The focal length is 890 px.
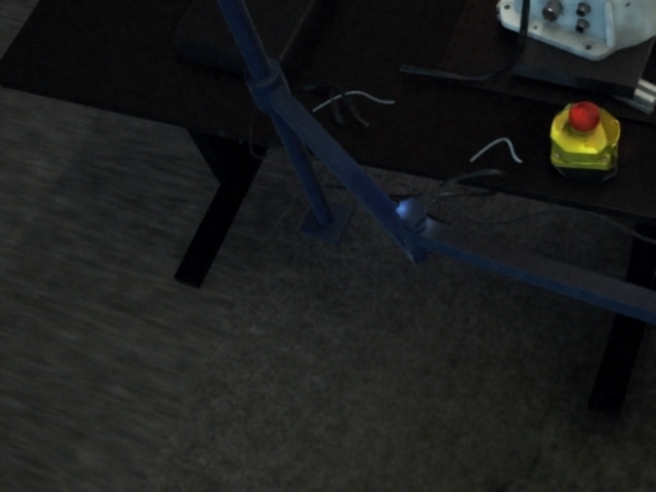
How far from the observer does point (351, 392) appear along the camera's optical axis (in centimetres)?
190.6

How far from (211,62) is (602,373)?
964 mm

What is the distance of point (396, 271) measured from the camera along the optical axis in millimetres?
2020

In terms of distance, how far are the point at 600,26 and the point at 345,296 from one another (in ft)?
3.281

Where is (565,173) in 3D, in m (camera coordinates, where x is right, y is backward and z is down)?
(0.310, -1.159, -0.094)

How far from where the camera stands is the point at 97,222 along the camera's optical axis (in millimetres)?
2270

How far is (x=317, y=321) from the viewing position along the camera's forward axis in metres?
2.003

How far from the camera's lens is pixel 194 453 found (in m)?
1.917

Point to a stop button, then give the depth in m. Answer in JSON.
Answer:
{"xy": [579, 145], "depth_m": 1.105}

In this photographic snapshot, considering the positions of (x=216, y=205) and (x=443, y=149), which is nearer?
(x=443, y=149)

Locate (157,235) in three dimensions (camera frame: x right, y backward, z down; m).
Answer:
(-0.425, -2.212, -0.027)

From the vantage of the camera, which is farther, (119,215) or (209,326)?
(119,215)

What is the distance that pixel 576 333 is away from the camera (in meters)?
1.858

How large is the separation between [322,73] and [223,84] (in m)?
0.157

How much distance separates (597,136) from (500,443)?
0.860 meters

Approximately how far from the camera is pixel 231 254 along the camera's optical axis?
2137 millimetres

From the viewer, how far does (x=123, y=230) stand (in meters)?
2.242

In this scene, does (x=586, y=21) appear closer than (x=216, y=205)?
Yes
